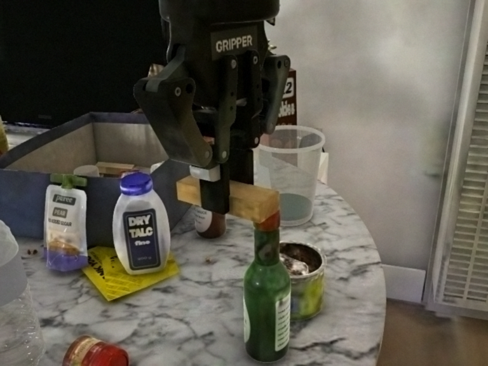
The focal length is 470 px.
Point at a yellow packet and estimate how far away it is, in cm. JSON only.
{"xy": [116, 275], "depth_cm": 63.9}
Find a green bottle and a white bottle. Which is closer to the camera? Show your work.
Green bottle: at (262, 337), depth ~ 47.9 cm
White bottle: at (151, 239), depth ~ 62.0 cm
Depths: 47.9 < 62.0
Closer: green bottle
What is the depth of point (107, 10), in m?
1.36
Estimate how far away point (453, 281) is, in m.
1.46
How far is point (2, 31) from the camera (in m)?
1.50
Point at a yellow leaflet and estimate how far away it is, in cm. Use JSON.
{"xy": [94, 257], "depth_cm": 68.6}
